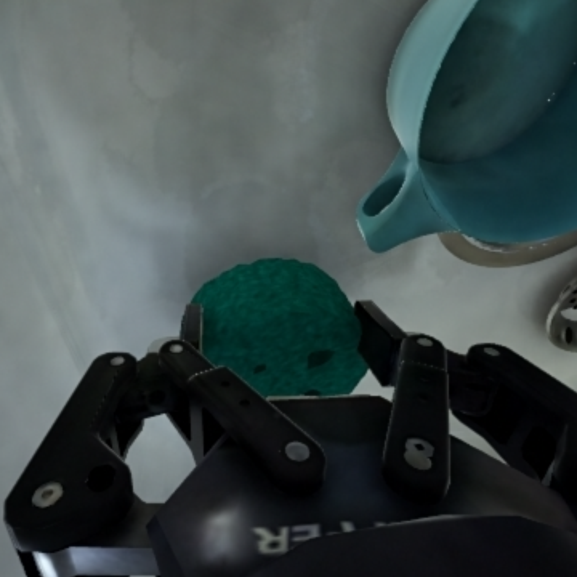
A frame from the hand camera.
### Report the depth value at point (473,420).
About 13.1 centimeters

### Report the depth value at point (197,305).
About 15.1 centimeters

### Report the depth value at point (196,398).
About 9.3 centimeters

